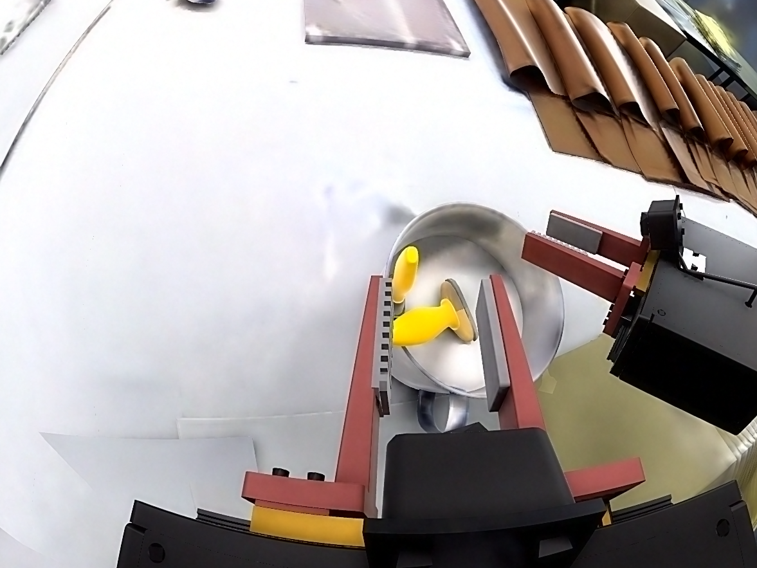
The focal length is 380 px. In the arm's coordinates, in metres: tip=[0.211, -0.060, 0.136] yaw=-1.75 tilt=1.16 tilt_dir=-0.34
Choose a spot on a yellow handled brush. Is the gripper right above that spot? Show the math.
Yellow handled brush: pixel (462, 324)
Where the gripper would land: (346, 356)
Error right in the image ≈ 0.077 m
Error up in the image ≈ 0.020 m
Image right, in the arm's axes = (cos(yaw), sin(yaw)) = (cos(-1.75), sin(-1.75)) = (-0.178, -0.984)
Image up, in the arm's axes = (-sin(yaw), cos(yaw)) = (0.984, -0.178)
Move = error right × image right + error up × image up = 0.077 × (-0.178, -0.984) + 0.020 × (0.984, -0.178) = (0.006, -0.079) m
Target = tip + move = (0.211, -0.060) + (0.006, -0.079) = (0.217, -0.139) m
Length of the move = √(0.006² + (-0.079)²) = 0.079 m
Lined up (within 0.02 m)? 0.079 ≥ 0.02, so no
